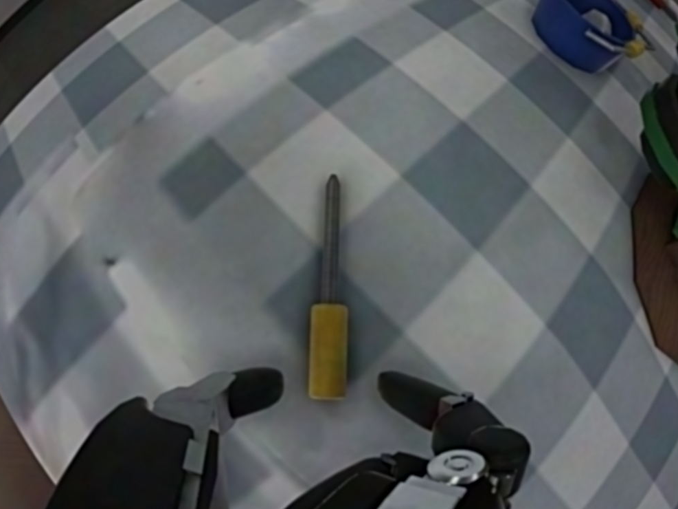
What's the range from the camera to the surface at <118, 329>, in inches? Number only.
5.9
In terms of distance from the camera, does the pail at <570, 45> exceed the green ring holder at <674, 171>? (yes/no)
yes
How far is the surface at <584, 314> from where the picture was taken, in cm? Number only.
16.3
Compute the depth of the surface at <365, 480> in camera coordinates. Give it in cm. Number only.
6.1
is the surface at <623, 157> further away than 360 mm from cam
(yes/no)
no
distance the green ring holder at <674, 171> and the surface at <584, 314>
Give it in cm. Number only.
9.1
